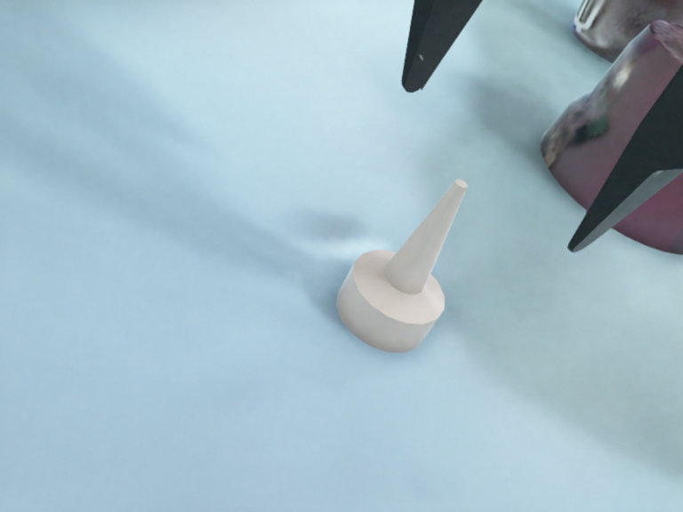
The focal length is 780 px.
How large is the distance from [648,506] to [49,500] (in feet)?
0.479

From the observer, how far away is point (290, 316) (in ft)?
0.662

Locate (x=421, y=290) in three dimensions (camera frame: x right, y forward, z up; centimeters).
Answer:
(2.1, 20.4, -0.9)

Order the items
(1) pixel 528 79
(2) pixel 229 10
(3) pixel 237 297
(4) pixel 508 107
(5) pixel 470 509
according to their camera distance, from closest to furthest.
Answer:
(5) pixel 470 509
(3) pixel 237 297
(2) pixel 229 10
(4) pixel 508 107
(1) pixel 528 79

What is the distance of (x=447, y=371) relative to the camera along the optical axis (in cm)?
20.9

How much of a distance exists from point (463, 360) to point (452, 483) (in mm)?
41

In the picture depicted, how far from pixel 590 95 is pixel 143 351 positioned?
8.64 inches

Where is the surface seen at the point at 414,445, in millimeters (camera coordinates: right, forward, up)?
(17, 186, -45)

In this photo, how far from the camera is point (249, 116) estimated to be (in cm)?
26.2

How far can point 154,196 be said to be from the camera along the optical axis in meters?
0.215

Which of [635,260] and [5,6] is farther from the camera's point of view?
[635,260]

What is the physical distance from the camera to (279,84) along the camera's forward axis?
0.934 ft

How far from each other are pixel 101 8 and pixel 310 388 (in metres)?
0.168

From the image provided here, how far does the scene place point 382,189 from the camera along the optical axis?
0.260 metres

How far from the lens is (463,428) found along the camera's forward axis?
196 mm

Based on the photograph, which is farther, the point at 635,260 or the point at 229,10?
the point at 229,10

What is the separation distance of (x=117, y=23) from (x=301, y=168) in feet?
0.285

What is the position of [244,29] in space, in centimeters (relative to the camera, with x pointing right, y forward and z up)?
(-3.8, 30.5, 8.8)

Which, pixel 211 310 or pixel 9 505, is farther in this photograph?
pixel 211 310

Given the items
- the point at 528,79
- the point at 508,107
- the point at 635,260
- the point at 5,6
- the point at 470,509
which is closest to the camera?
the point at 470,509

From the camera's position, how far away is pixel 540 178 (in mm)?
309

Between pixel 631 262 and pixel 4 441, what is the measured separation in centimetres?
22.3

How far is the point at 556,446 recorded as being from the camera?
0.204 m
